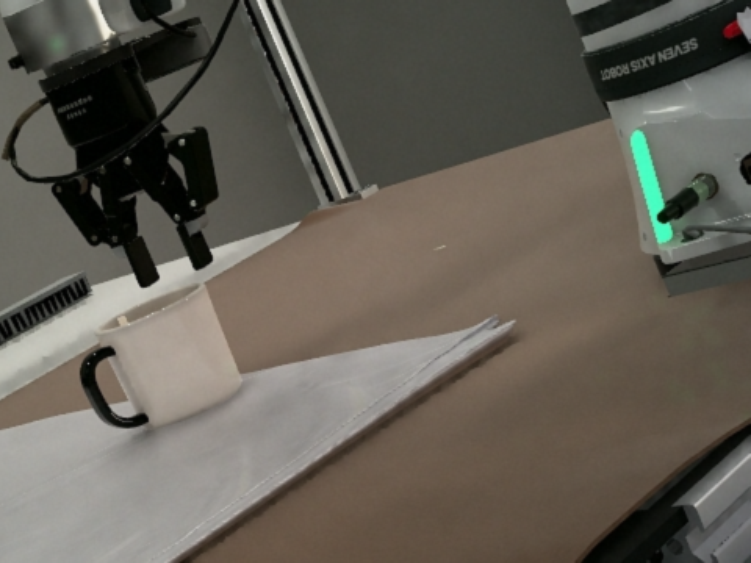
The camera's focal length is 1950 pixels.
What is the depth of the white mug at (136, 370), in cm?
153.7
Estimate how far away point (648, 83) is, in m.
1.252
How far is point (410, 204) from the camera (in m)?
2.215
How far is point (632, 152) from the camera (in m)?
1.267
